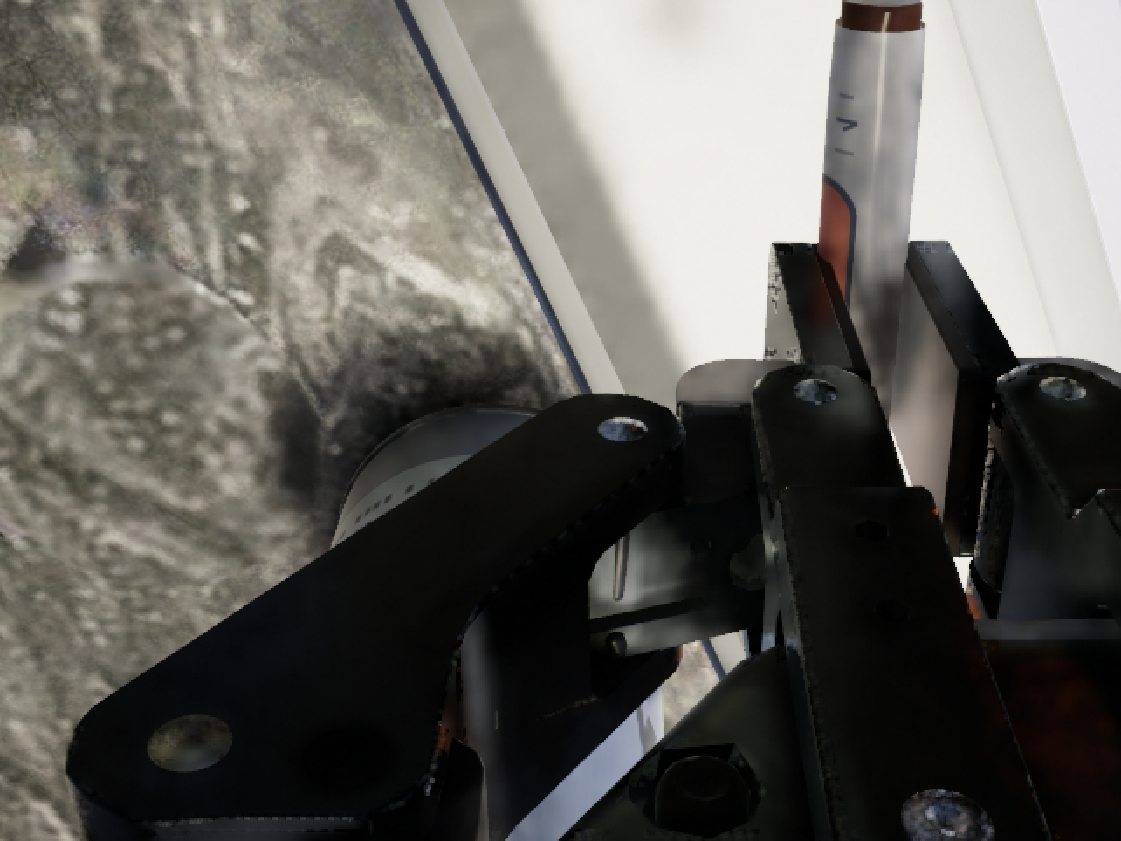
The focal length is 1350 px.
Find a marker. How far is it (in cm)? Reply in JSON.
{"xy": [852, 201], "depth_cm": 15.3}
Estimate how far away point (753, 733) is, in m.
0.088
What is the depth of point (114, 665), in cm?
34.5
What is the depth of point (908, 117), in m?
0.149
